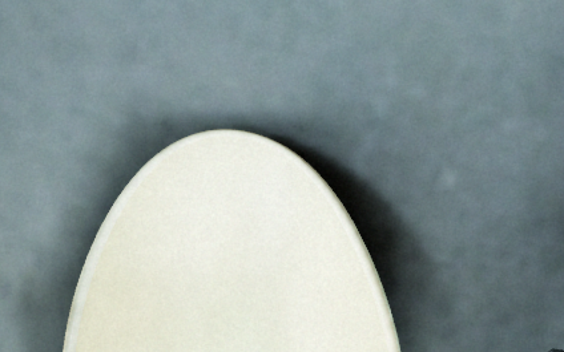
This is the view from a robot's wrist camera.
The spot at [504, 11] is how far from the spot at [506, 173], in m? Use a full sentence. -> The straight-line distance between the spot at [506, 173] and the spot at [504, 11] is 0.018 m.
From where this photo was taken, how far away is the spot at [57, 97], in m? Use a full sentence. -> By my estimate, the spot at [57, 97] is 0.152 m from the camera.
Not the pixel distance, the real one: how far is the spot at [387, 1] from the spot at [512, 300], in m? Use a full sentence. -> Measured point to point, the spot at [387, 1] and the spot at [512, 300] are 0.037 m apart.
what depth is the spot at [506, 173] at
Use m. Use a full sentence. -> Looking through the camera, the spot at [506, 173] is about 0.156 m away.
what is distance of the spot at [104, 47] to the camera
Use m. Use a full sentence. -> The range from the camera to the spot at [104, 47] is 0.149 m.
